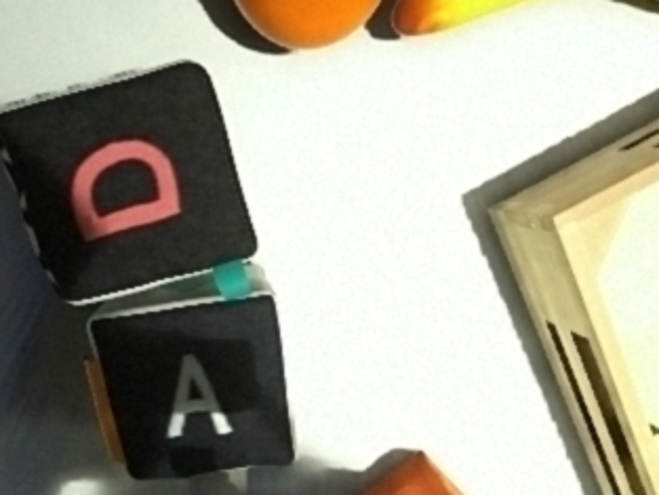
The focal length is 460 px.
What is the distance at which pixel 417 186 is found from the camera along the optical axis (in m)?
0.270

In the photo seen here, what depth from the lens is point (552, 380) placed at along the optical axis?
30.6 centimetres

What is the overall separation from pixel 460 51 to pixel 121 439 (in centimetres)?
24.8

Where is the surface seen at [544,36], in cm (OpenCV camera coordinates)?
(10.0, -10.1, 27.5)

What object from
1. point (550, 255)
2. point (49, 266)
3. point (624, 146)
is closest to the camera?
point (49, 266)

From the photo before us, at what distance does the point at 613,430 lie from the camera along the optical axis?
10.96 inches

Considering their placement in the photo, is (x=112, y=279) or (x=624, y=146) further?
(x=624, y=146)

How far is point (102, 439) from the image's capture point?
0.246 metres

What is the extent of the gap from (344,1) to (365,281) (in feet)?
0.454

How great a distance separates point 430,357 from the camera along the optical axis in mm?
286

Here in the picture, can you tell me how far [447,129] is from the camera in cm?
27.0

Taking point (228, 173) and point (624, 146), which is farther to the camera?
point (624, 146)

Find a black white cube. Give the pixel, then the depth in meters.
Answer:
(89,161), 0.155 meters

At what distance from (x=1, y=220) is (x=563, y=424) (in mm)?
353

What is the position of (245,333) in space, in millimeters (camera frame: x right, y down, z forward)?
(-36, 36, 177)

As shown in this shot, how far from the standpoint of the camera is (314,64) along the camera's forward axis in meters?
0.249

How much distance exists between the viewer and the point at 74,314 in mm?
234

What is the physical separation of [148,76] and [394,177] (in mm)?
146
